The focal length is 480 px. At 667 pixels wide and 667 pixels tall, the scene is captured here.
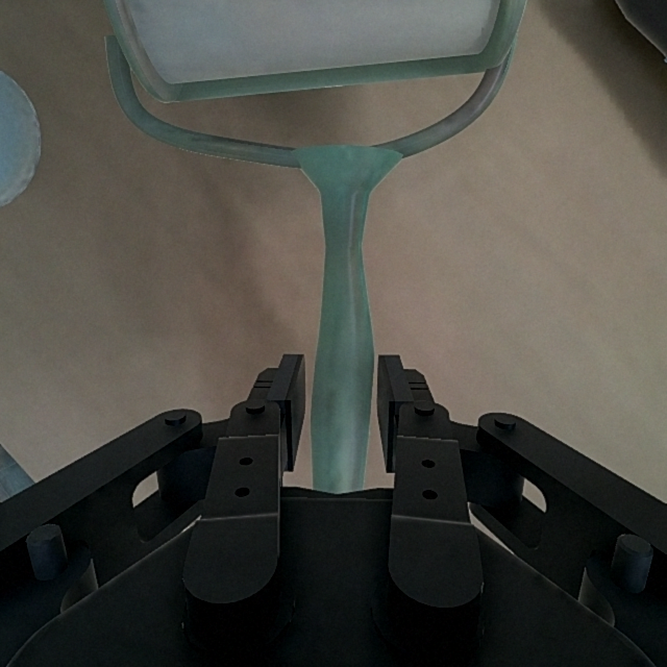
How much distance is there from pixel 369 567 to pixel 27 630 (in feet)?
0.167

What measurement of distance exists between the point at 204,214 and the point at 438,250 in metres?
0.115

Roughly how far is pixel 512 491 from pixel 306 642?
2.63 inches

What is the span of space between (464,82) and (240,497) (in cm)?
21.6

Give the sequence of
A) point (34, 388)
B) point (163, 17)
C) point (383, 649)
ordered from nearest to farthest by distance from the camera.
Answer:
1. point (383, 649)
2. point (163, 17)
3. point (34, 388)

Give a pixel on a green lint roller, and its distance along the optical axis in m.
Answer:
(348, 38), 0.123 m

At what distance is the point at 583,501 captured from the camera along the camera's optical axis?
8.6 cm

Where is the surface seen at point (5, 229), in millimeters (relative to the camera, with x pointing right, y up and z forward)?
(-164, 52, 239)

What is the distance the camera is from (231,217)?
0.233m

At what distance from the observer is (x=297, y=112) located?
0.227 m

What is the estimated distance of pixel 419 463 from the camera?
0.288 feet

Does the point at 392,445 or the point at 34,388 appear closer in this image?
the point at 392,445

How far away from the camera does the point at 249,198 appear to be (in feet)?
0.761

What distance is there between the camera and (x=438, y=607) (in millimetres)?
56

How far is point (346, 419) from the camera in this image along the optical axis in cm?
15.2

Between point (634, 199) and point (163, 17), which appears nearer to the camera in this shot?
point (163, 17)

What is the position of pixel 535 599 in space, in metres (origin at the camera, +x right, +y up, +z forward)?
(0.028, -0.037, 0.067)

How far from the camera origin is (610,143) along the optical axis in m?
0.221
